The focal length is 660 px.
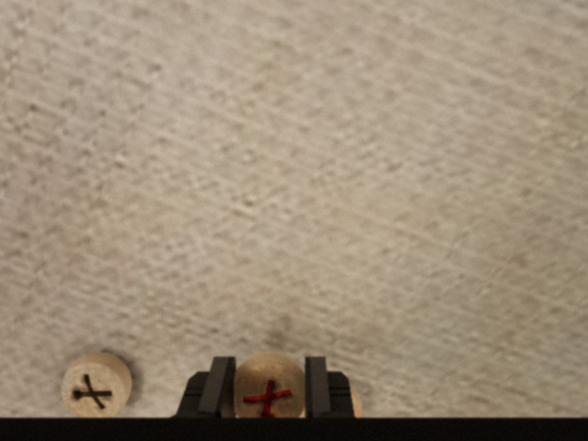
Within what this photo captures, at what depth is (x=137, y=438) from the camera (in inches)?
2.10

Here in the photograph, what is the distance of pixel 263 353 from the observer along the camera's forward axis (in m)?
0.218

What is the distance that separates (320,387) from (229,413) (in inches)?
1.18

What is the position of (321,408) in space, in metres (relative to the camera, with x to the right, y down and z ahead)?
(0.008, 0.052, 0.184)

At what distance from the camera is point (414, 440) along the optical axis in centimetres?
5.3

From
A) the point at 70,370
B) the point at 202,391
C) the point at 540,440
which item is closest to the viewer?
the point at 540,440

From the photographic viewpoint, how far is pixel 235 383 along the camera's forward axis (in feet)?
0.697

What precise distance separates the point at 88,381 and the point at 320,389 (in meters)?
0.101

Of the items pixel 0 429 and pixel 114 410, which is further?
pixel 114 410

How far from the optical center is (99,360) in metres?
0.249

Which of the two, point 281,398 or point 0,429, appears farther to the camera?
point 281,398

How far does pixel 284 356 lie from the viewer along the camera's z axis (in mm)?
218

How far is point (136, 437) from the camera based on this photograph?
0.053 meters

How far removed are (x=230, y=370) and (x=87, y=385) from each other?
0.244ft

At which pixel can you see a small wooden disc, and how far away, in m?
(106, 387), 0.249 m

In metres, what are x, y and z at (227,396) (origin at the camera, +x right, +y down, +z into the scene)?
(-0.020, 0.052, 0.197)

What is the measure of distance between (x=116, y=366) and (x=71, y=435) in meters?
0.207

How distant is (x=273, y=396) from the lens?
0.699 feet
